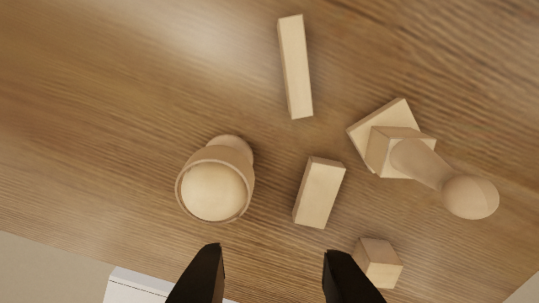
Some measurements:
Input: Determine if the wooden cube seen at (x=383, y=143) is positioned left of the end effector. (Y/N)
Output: N
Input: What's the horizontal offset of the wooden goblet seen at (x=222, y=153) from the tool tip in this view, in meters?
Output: 0.031 m left
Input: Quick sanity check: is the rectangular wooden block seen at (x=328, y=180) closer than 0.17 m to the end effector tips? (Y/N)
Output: Y
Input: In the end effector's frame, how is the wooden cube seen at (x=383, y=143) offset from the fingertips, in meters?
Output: 0.074 m right; 0.045 m up; 0.056 m forward
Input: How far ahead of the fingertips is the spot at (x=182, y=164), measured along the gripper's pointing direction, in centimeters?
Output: 8.9 cm
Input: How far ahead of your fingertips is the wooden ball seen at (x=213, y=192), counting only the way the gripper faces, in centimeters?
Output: 2.1 cm
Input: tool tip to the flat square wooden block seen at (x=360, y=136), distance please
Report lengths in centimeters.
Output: 11.3 cm
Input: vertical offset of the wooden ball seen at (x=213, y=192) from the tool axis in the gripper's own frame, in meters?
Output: 0.028 m up
